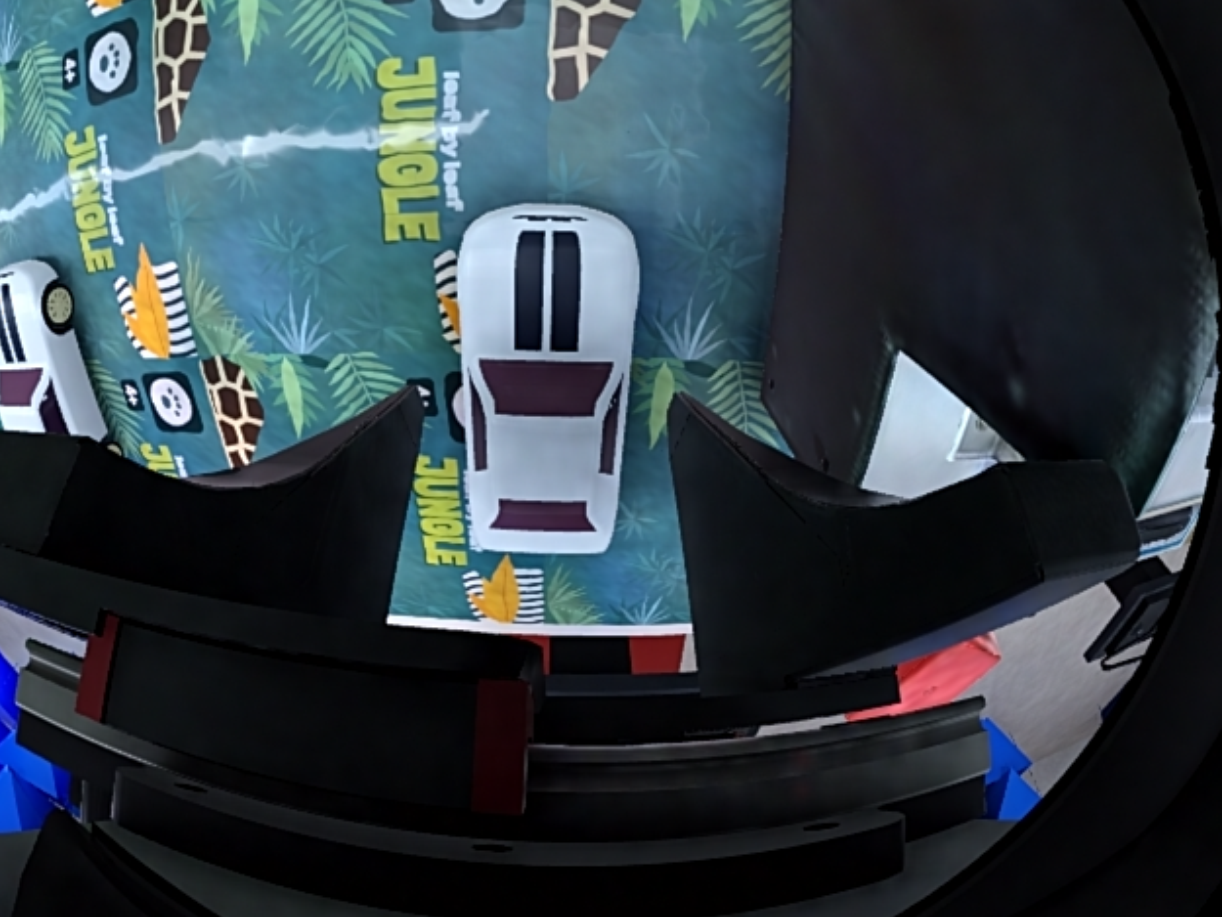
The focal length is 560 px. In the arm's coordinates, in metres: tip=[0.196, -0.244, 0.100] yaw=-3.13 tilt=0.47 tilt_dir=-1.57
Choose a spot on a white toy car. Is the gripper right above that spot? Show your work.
White toy car: pixel (32, 323)
Where the gripper would land: (546, 345)
Error right in the picture ≈ -0.213 m
Error up in the picture ≈ 0.012 m
Picture right, in the arm's axes = (cos(yaw), sin(yaw)) = (cos(-3.13), sin(-3.13)) = (-1.000, -0.012)
Picture up, in the arm's axes = (-sin(yaw), cos(yaw)) = (0.012, -1.000)
Move = error right × picture right + error up × picture up = -0.213 × (-1.000, -0.012) + 0.012 × (0.012, -1.000) = (0.213, -0.009) m
Target = tip + move = (0.196, -0.244) + (0.213, -0.009) = (0.409, -0.253) m
Distance to move = √(0.213² + (-0.009)²) = 0.213 m
Lined up (within 0.02 m)? 0.213 ≥ 0.02, so no
